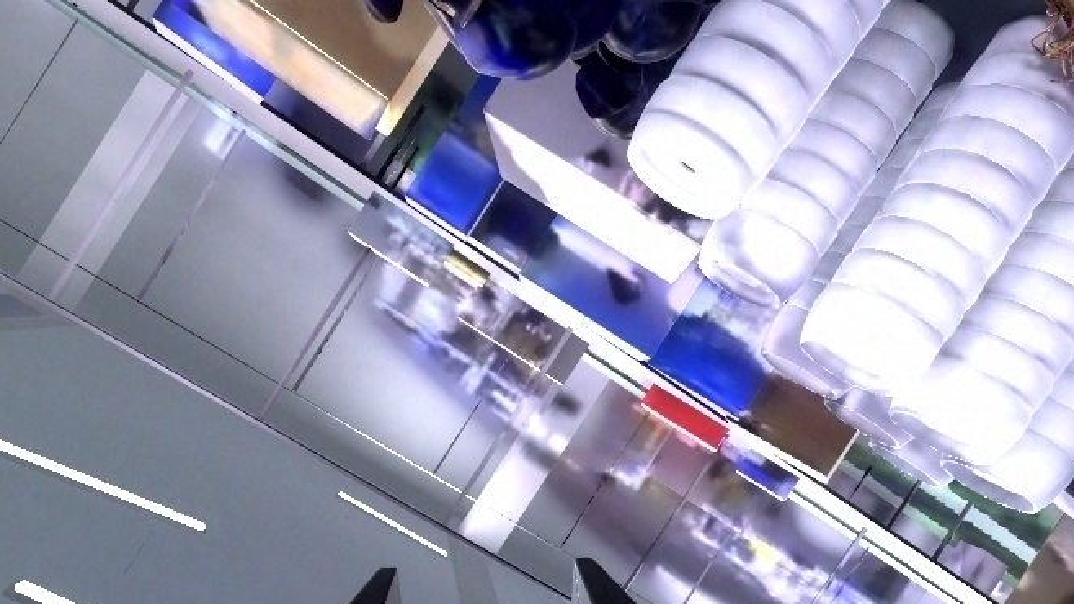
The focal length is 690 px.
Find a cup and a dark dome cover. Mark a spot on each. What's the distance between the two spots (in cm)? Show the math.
Cup: pixel (715, 155), depth ~ 49.8 cm
Dark dome cover: pixel (590, 22), depth ~ 56.4 cm
Offset in the image plane ~ 15.6 cm
Depth offset = 56.4 - 49.8 = 6.6 cm
Distance = sqrt(offset in the image plane**2 + depth offset**2) = sqrt(15.6**2 + 6.6**2) = 16.9 cm
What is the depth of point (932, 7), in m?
0.639
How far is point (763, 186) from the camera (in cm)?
65.5
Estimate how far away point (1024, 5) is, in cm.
58.4
